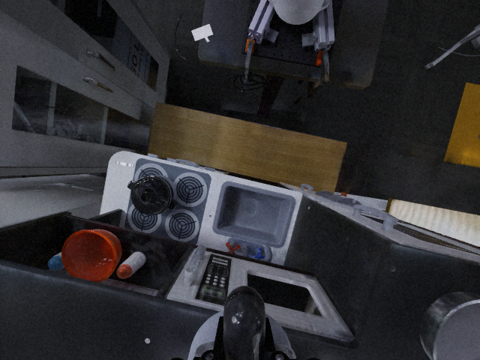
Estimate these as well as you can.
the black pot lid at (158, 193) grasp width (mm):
117
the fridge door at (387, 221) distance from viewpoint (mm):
289
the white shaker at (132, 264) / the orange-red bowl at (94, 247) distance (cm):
10.9
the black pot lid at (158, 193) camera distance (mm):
524
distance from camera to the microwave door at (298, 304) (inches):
12.2
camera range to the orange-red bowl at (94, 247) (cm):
39.3
